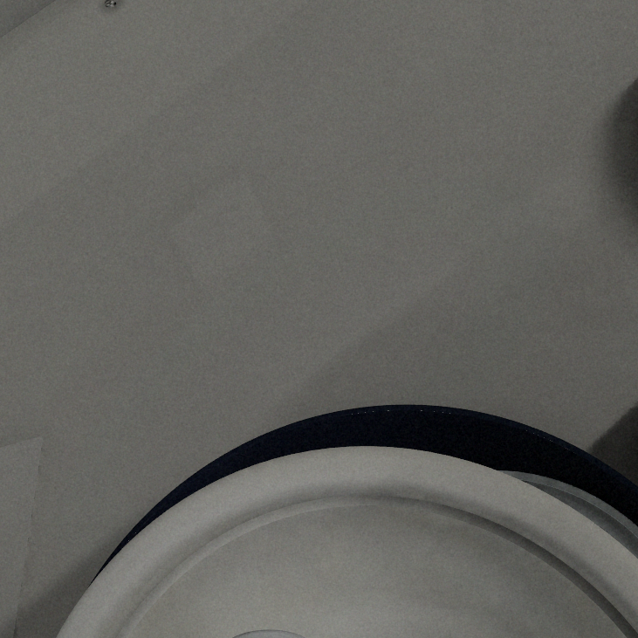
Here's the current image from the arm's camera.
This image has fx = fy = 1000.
I want to know how far the spot at (294, 69) is from the camera.
A: 149cm
B: 26cm
C: 83cm
D: 46cm
D: 46cm
Compare the spot at (140, 113) with the spot at (402, 516): which one is closer to the camera?
A: the spot at (140, 113)
B: the spot at (402, 516)
B: the spot at (402, 516)
Please report the distance between the lens and the spot at (557, 300).
A: 55cm
B: 36cm
B: 36cm
In this picture, how far from the camera is the spot at (368, 486)?
A: 21cm
B: 13cm
A: 21cm
The spot at (129, 344) is how far from the camera?
A: 24cm
B: 40cm
C: 14cm
D: 65cm
B: 40cm
i need the depth for the spot at (631, 425)
A: 17cm
B: 33cm
B: 33cm
Distance, the spot at (140, 113) to the spot at (402, 516)?
A: 143cm
B: 66cm
C: 311cm
D: 30cm
D: 30cm
Please estimate how far the spot at (294, 69) lies from the spot at (557, 300).
A: 35cm
B: 18cm
C: 68cm
B: 18cm
